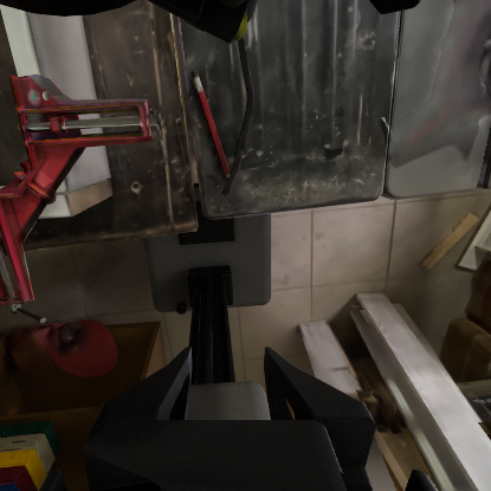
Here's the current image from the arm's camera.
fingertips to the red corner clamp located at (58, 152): 0.212 meters
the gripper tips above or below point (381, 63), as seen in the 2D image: below
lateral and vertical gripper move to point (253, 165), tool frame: right: 0.037 meters / up: 0.084 meters
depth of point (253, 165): 0.385 meters
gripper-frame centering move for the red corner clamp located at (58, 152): left: 0.134 meters / up: 0.103 meters
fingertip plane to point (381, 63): 0.271 meters
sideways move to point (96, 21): left: 0.132 meters
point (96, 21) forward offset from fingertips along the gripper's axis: 0.257 meters
